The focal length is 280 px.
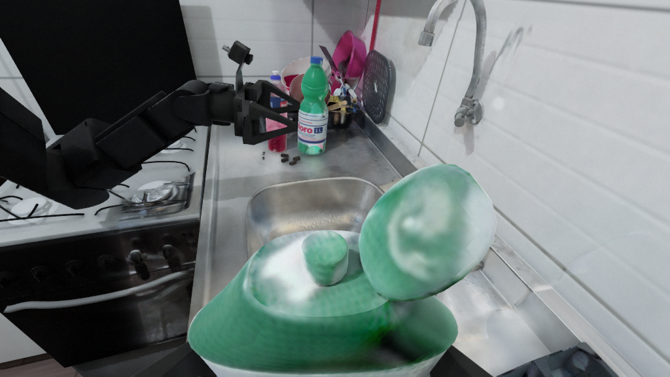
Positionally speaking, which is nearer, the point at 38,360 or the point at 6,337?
the point at 6,337

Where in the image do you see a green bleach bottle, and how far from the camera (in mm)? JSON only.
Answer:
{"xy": [313, 95], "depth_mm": 782}

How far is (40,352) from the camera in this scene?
111.2 cm

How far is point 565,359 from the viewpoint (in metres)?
0.404

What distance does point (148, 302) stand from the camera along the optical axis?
81.4 centimetres

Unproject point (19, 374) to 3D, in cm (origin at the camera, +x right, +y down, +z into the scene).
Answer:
(-127.9, 75.4, 113.9)

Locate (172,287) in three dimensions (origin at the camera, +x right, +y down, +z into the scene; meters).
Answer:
(-0.468, 0.285, 0.809)

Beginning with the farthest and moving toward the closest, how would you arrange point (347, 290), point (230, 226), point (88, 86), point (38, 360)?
point (38, 360)
point (88, 86)
point (230, 226)
point (347, 290)

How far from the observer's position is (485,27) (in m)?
0.460

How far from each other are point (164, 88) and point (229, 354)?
116.6cm

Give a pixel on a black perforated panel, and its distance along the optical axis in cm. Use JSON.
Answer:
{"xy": [375, 85], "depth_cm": 93.6}

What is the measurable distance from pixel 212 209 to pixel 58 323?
0.572 meters

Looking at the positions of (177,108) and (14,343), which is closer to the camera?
(177,108)

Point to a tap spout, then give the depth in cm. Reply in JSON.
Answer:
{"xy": [477, 62], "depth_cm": 50.3}

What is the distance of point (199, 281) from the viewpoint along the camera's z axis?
488 millimetres

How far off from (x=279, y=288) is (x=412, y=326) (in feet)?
0.107

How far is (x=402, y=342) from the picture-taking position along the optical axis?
6.5cm

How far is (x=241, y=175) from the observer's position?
0.770 m

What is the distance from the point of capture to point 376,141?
96.3cm

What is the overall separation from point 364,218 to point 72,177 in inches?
25.66
